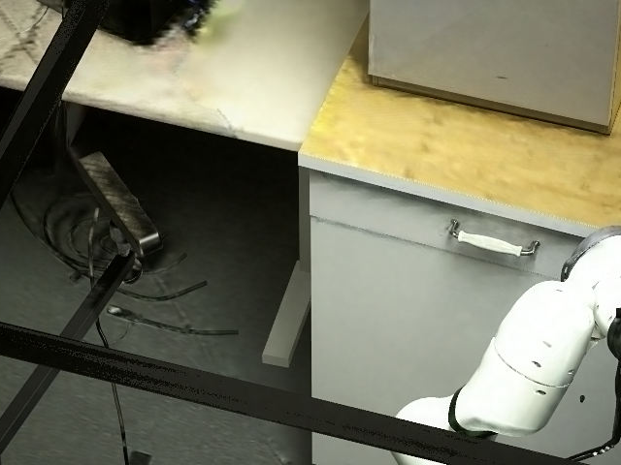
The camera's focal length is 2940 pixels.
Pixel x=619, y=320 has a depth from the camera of 3.6 m.
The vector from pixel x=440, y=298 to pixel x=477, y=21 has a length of 0.5 m.
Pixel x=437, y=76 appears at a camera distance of 4.5 m.
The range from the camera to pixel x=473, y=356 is 4.7 m.
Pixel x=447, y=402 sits 3.7 m from the camera.
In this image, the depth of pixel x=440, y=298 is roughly 4.6 m.
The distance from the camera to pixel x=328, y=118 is 4.5 m.
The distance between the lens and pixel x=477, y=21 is 4.4 m.
